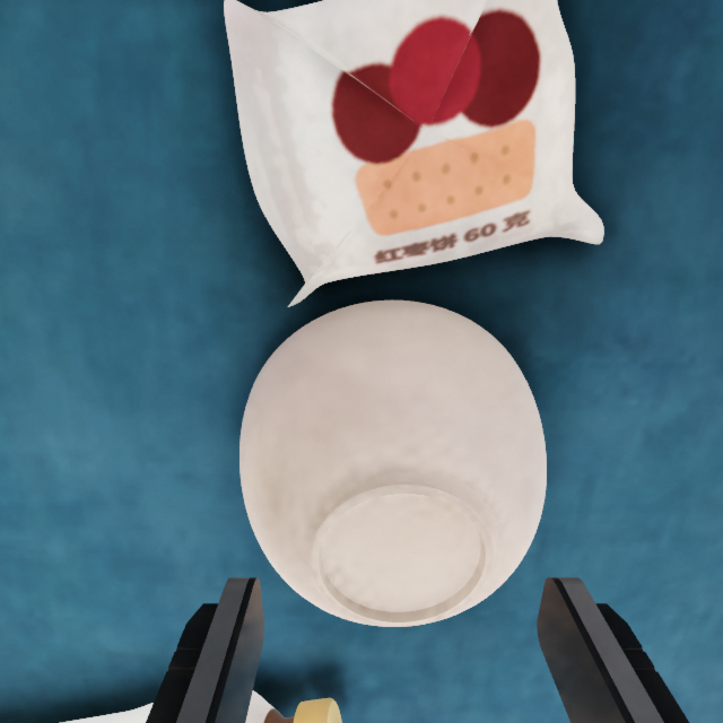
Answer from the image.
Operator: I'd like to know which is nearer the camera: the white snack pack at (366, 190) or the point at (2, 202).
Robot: white snack pack at (366, 190)
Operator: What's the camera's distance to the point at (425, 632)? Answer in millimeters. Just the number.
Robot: 223
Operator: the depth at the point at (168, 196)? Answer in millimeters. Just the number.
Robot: 148
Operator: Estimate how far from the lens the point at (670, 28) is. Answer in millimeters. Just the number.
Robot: 132
